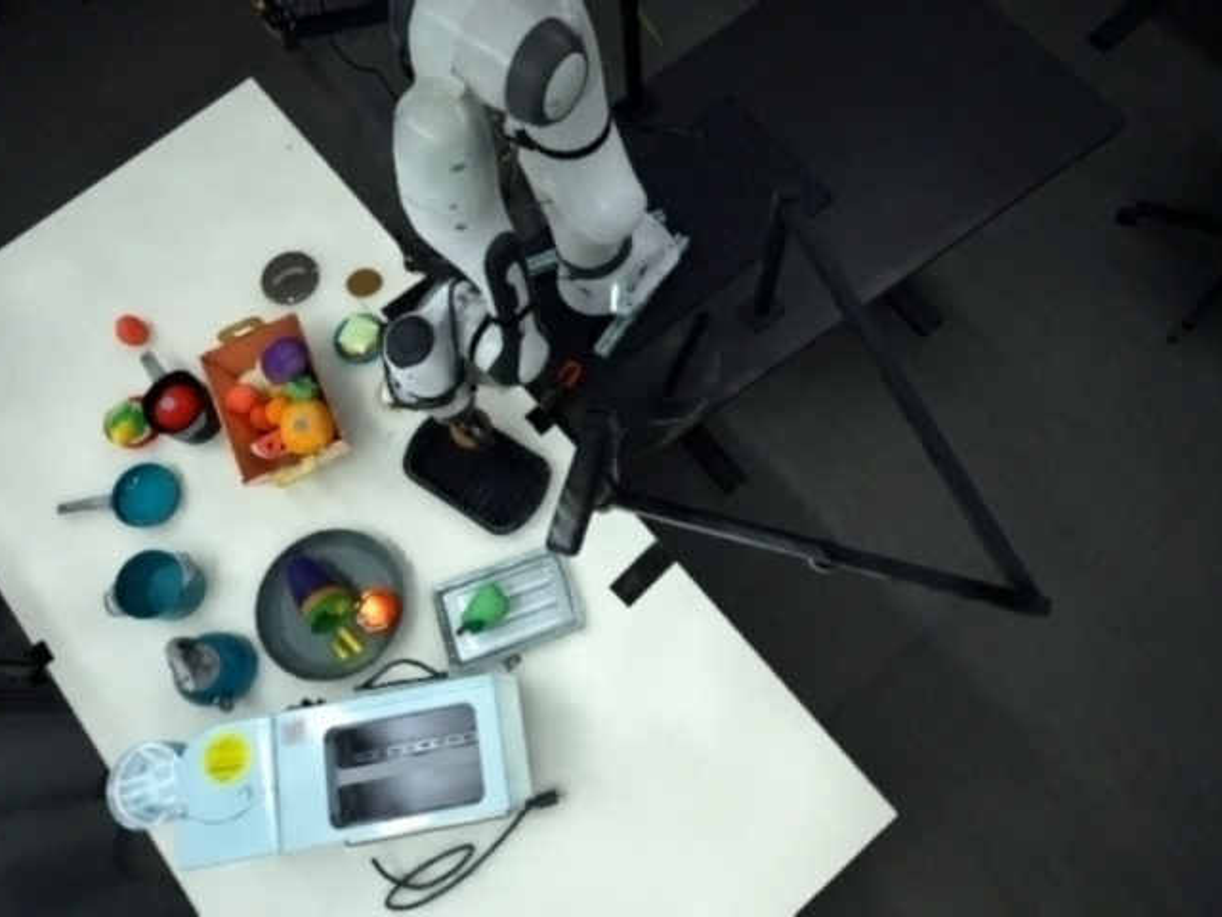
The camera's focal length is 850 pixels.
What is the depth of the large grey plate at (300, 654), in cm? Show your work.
Physical span ~ 25.0 cm
Edges: (329, 529), (329, 682)
Span in the image = 682 - 529 = 153 px
Distance from the camera = focal length * physical span / span in the image = 850 * 25.0 / 153 = 138.9 cm
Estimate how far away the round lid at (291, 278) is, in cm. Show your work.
Physical span ~ 10.8 cm
Edges: (261, 278), (318, 278)
Span in the image = 318 - 261 = 57 px
Distance from the camera = focal length * physical span / span in the image = 850 * 10.8 / 57 = 161.1 cm
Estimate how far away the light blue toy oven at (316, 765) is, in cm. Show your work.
Physical span ~ 20.3 cm
Edges: (304, 699), (330, 842)
Span in the image = sqrt((330 - 304)**2 + (842 - 699)**2) = 145 px
Distance from the camera = focal length * physical span / span in the image = 850 * 20.3 / 145 = 119.0 cm
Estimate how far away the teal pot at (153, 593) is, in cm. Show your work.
Physical span ~ 12.0 cm
Edges: (152, 620), (158, 550)
Span in the image = sqrt((158 - 152)**2 + (620 - 550)**2) = 70 px
Distance from the camera = focal length * physical span / span in the image = 850 * 12.0 / 70 = 145.7 cm
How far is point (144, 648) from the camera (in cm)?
142.6
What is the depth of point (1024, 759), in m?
2.020
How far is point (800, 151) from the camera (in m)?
1.635
